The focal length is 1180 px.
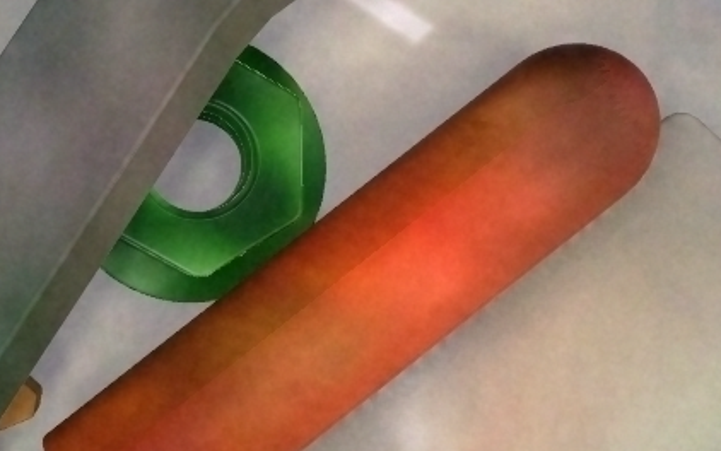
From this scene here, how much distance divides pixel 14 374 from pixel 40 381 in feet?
0.069

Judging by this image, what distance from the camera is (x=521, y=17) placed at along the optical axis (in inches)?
6.05

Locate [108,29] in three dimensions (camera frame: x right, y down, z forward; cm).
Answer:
(-2.6, -2.0, 12.0)

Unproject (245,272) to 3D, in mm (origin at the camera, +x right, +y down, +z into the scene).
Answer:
(-14, 6, 144)

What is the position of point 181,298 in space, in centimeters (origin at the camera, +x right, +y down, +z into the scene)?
(-2.2, 0.9, 14.2)

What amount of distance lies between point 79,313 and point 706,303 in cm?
7.6

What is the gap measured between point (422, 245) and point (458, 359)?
0.024 metres

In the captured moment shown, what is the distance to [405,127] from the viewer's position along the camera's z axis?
150 millimetres

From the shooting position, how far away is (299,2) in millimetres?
148

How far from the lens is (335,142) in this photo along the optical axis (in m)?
0.149

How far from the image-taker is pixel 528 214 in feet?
0.428

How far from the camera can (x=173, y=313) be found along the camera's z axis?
0.144m

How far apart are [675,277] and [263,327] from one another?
54 millimetres

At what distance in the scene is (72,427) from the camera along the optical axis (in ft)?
0.418

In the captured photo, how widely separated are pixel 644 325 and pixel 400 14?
49mm

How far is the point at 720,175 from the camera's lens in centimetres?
15.1

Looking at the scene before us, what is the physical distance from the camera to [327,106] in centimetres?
14.8

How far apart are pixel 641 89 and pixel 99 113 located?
59 millimetres
